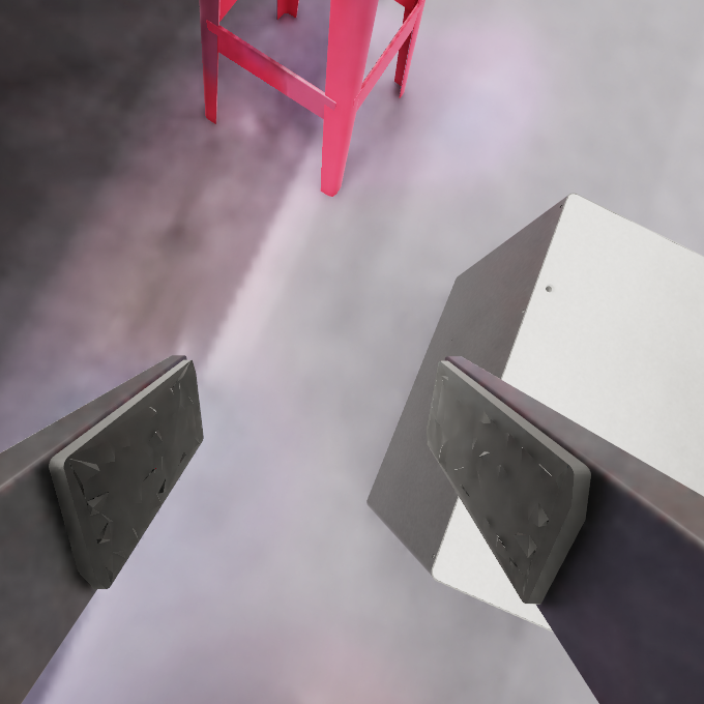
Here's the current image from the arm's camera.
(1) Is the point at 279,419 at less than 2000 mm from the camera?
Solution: Yep
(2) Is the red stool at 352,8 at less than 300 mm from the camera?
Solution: Nope
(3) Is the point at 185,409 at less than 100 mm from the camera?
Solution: Yep
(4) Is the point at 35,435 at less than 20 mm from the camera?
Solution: Nope
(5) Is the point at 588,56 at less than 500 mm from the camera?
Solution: Nope
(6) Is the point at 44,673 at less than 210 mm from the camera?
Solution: Nope
